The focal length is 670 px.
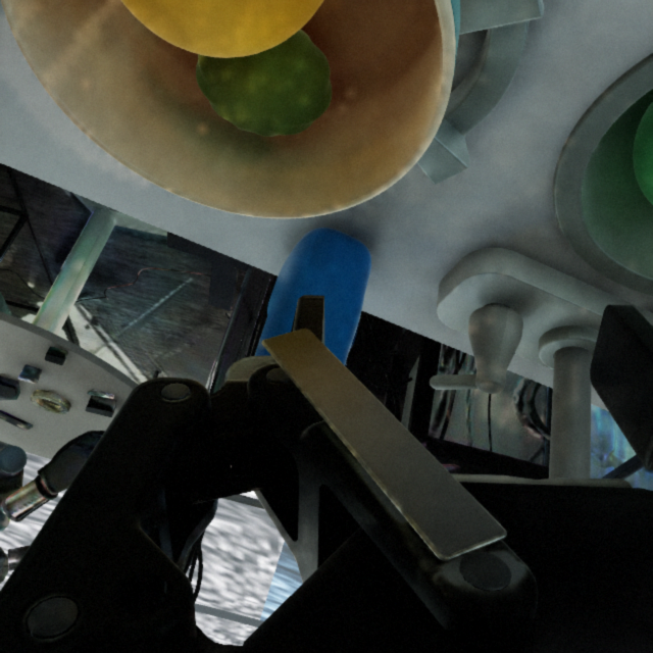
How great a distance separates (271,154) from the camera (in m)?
0.244

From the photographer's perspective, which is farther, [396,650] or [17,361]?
[17,361]

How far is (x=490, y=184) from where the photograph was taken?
0.312 metres

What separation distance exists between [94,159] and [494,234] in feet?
0.696

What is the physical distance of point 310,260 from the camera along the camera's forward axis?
1.107 ft

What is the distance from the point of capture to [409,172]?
1.039 ft

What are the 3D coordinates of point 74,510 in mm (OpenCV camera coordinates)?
(-34, 25, 91)

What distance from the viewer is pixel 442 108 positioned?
17.9cm

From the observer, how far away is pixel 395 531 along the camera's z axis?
83mm

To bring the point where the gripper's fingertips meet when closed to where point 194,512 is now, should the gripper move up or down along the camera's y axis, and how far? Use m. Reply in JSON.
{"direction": "down", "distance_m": 0.036}

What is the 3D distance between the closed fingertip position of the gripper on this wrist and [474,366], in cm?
181.6

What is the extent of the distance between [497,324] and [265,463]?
0.244m

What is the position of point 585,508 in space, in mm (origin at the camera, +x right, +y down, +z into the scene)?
(37, 26, 95)

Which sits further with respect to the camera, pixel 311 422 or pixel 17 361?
pixel 17 361

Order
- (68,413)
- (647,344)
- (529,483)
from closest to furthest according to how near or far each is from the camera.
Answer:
(529,483) → (647,344) → (68,413)

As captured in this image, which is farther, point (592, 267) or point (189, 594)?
point (592, 267)

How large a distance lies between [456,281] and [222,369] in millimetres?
1720

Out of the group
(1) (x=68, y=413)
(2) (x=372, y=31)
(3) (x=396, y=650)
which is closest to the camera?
(3) (x=396, y=650)

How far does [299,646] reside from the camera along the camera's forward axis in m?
0.075

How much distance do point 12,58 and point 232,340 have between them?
70.31 inches

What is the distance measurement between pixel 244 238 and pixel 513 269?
0.491 ft

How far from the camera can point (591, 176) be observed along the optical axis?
32.2 centimetres

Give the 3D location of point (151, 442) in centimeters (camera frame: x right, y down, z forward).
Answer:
(-2.7, 1.8, 10.5)

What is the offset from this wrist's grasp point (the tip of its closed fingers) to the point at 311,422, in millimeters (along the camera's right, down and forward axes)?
(-36, 17, -66)

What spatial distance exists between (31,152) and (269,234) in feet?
0.441

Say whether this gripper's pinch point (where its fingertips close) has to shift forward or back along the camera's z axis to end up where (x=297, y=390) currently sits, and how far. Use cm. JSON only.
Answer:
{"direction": "back", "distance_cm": 5.7}

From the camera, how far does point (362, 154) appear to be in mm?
226
